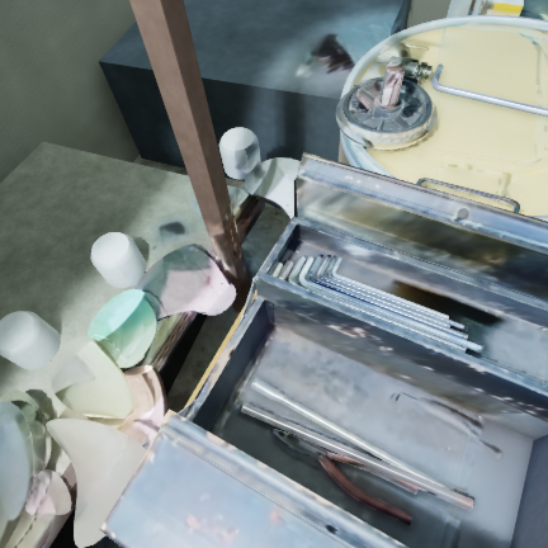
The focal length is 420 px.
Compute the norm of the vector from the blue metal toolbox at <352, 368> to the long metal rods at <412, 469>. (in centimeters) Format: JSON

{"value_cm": 13.8}

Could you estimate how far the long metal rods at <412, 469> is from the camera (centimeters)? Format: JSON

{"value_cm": 49.2}

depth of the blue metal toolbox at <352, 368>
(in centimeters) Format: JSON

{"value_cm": 57.3}

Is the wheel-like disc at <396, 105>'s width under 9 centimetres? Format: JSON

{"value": false}

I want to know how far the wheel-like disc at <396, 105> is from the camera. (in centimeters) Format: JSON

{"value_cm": 52.7}

